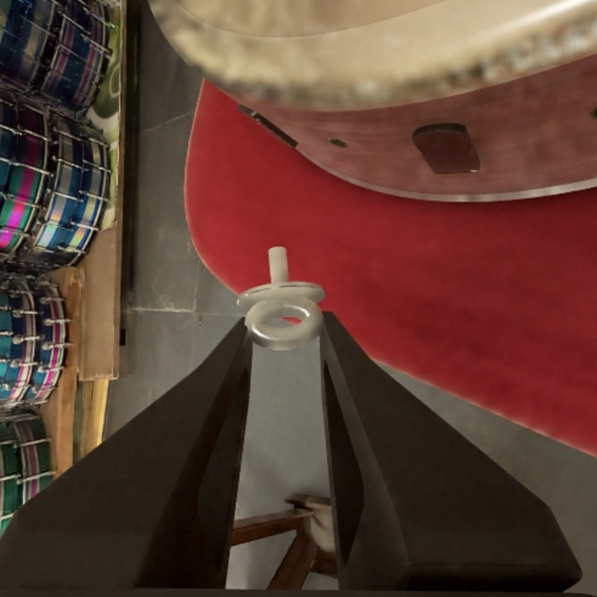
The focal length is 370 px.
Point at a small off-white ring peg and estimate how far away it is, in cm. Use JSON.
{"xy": [280, 305], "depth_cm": 10.7}
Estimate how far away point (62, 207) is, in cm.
99.0
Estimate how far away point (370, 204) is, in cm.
19.8
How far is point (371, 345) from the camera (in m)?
0.208
